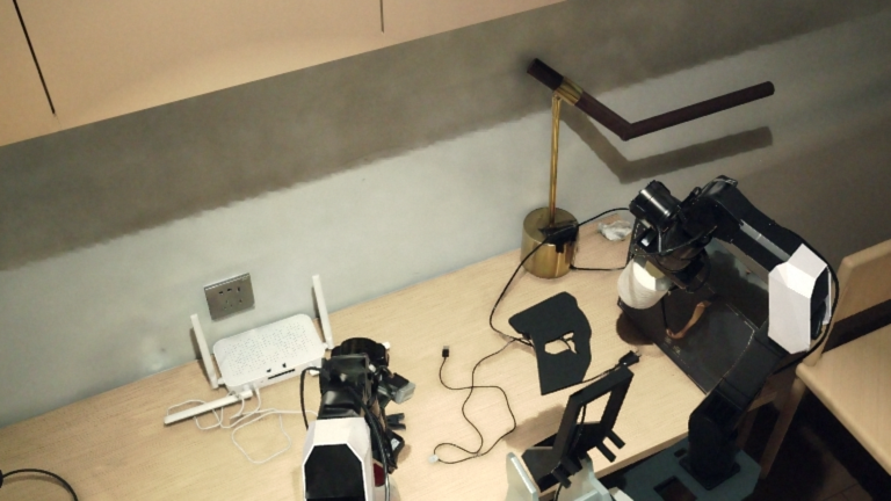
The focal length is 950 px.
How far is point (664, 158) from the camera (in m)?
2.110
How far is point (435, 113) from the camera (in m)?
1.722
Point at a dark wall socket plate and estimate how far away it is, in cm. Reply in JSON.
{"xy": [234, 291], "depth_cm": 177.3}
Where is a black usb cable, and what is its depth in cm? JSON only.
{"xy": [444, 350], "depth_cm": 186.7}
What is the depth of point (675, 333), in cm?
176.8
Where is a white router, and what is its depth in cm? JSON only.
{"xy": [266, 358], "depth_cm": 181.5}
